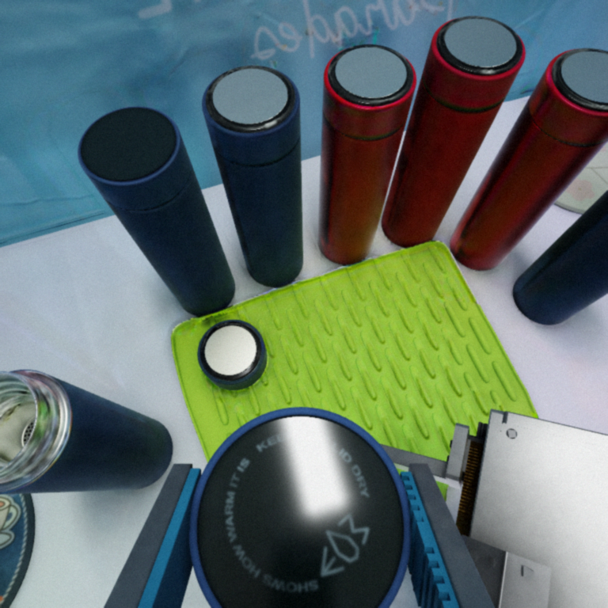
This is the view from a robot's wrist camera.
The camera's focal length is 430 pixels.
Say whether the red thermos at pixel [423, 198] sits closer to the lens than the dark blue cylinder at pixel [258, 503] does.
no
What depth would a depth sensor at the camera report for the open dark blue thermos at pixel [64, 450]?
about 22.2 cm
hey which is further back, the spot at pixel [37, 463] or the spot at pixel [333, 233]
the spot at pixel [333, 233]
